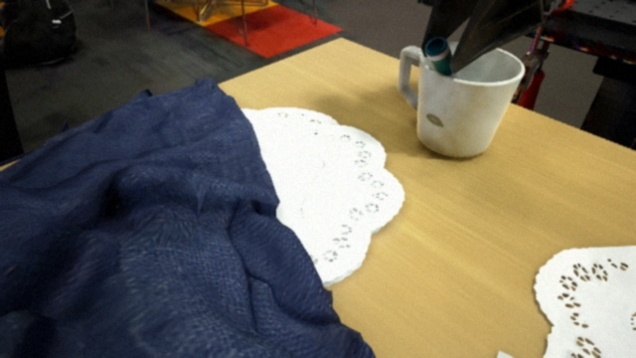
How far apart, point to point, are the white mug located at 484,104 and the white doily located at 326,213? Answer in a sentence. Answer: They're about 171 millimetres apart.
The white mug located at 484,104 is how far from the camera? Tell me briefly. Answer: Maybe 390 millimetres.
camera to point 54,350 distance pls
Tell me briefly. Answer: 161 millimetres or so.
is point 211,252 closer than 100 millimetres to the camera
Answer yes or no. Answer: No
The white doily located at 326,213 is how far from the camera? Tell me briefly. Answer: Roughly 372 millimetres.
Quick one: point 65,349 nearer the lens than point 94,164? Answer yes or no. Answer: Yes
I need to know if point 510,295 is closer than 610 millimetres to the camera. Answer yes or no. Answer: Yes
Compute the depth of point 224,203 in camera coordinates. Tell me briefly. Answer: Depth: 302 millimetres.
